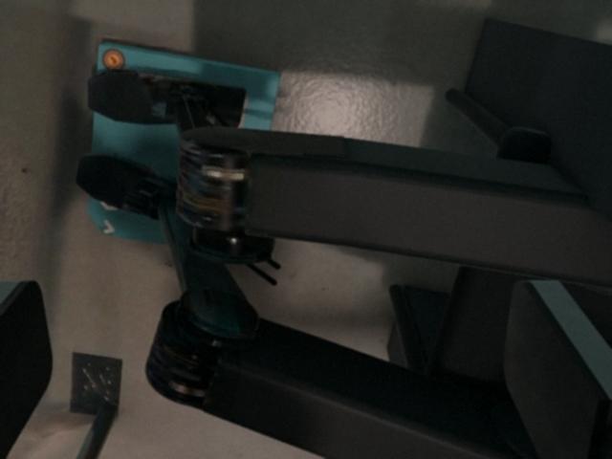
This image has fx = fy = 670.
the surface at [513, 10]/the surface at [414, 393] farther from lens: The surface at [513, 10].
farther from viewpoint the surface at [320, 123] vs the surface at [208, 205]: The surface at [320, 123].
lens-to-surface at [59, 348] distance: 134.5 cm.
